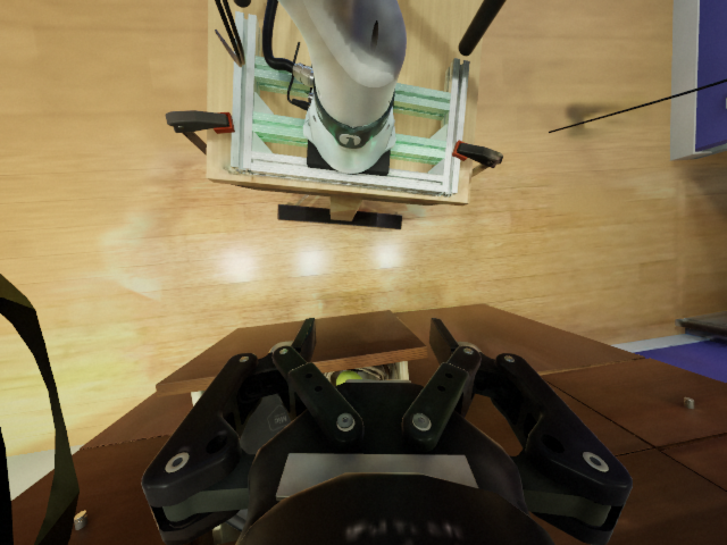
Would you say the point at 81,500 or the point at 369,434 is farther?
the point at 81,500

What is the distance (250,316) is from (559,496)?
1.33 m

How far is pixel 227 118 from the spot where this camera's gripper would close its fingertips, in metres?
0.49

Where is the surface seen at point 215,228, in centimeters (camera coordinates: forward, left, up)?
(114.7, 76.6, 22.6)

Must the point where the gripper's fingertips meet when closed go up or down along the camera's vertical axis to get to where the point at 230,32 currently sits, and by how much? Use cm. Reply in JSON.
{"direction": "up", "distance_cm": 29.0}

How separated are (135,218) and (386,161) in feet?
4.40

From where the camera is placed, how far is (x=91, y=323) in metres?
1.11

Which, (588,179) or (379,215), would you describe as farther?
(588,179)

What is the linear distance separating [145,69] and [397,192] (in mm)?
1465

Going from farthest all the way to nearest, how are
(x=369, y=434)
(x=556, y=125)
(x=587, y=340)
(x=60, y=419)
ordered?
(x=556, y=125), (x=587, y=340), (x=369, y=434), (x=60, y=419)

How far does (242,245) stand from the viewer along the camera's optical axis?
1168mm

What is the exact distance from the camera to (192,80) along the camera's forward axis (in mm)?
1087

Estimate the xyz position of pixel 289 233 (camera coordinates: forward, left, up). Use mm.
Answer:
(1190, 399, 210)

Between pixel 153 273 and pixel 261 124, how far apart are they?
1.14 m

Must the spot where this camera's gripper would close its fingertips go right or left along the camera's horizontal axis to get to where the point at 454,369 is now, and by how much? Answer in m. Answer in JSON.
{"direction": "right", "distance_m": 0.033}

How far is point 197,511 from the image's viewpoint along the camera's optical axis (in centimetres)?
6.7

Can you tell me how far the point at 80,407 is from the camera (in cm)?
113.4

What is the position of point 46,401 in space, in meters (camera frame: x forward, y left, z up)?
(1.114, 1.592, -0.647)

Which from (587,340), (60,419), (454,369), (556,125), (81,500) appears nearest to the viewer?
(60,419)

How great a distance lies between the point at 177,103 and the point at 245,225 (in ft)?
2.14

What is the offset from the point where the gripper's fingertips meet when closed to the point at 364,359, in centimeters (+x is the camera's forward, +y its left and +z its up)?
(12.2, 0.6, -7.7)

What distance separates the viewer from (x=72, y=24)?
1.02 metres

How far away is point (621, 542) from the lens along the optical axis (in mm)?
258

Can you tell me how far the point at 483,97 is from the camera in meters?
1.26

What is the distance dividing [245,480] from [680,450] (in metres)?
0.66

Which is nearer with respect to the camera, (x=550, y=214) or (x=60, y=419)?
(x=60, y=419)

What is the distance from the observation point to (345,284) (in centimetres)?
124.5
